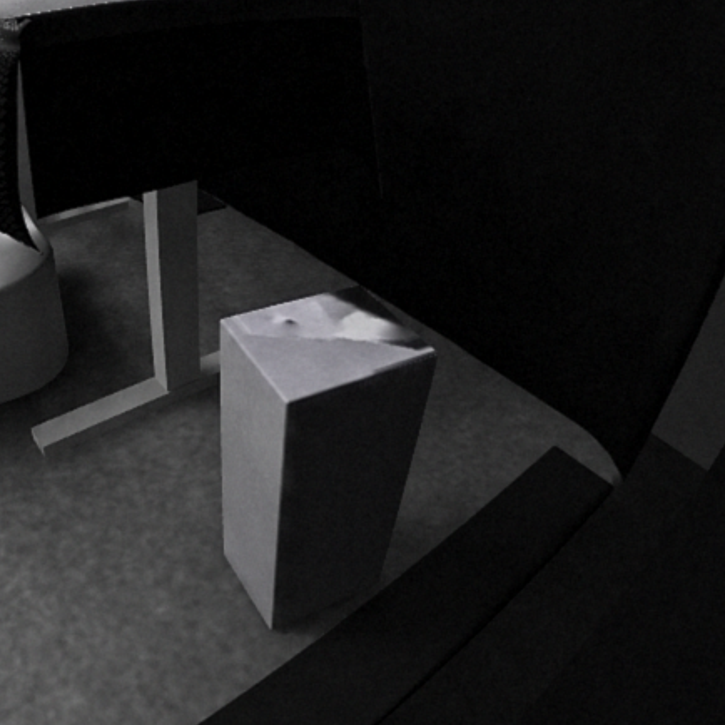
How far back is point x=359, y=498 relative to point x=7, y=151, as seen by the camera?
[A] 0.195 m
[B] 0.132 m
A
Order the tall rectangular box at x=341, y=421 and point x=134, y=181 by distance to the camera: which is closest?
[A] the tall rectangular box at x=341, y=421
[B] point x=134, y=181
A
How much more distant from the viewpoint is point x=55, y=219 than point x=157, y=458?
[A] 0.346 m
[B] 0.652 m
B
